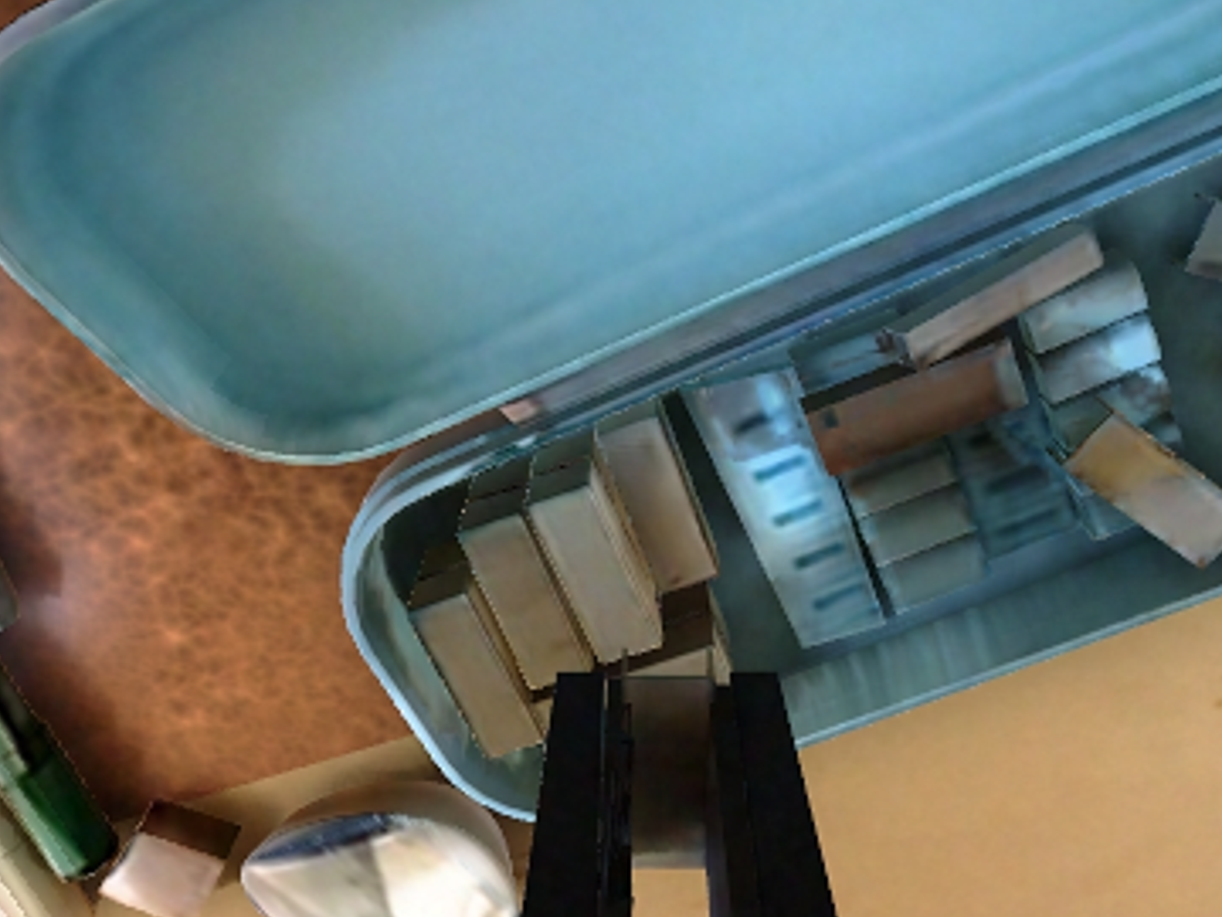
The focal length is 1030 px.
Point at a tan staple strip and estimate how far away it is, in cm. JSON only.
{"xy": [1098, 463], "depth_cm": 16.4}
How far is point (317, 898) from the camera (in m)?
0.204
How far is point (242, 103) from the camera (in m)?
0.130
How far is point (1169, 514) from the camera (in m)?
0.167
